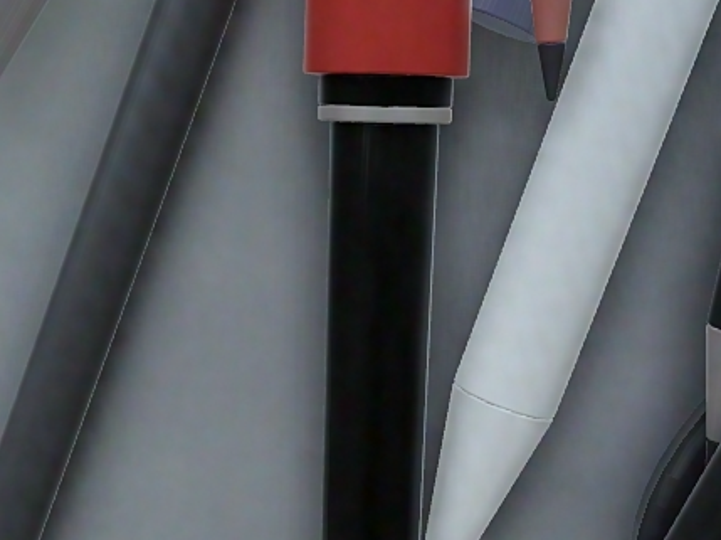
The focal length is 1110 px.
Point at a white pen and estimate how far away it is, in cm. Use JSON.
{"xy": [592, 180], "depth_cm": 10.7}
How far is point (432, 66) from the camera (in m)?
0.100
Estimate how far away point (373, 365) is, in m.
0.108
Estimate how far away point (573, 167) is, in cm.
10.8
